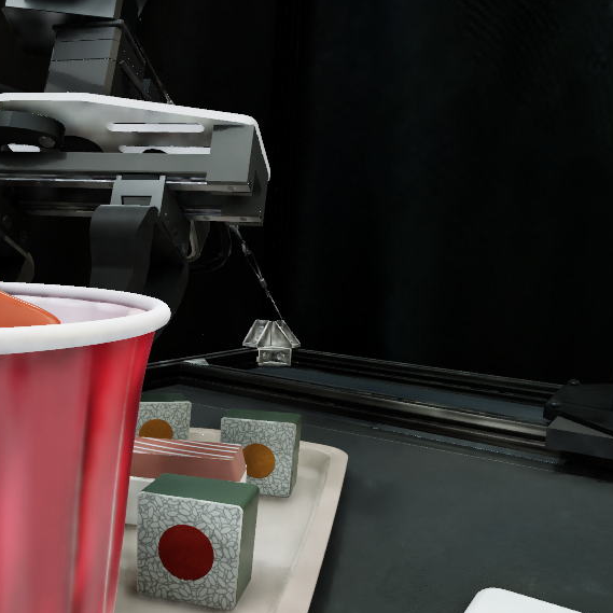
(1) Which is nearer to us in this shot, the spot at x=336, y=79 or the sushi slice seen at x=186, y=535? Answer in JSON.
Solution: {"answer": "sushi slice seen at x=186, y=535"}
(2) Which is further into the scene, the spot at x=460, y=198 or the spot at x=4, y=481? Answer in JSON.
Solution: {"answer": "spot at x=460, y=198"}
(3) Using depth, how far is the sushi slice seen at x=186, y=535 from the spot at x=387, y=318, in metres? Answer in JSON.
Solution: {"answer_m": 0.541}
(4) I want to know how far the spot at x=387, y=318 is from the camera. Answer in metres. Answer in JSON.
Solution: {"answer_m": 0.737}
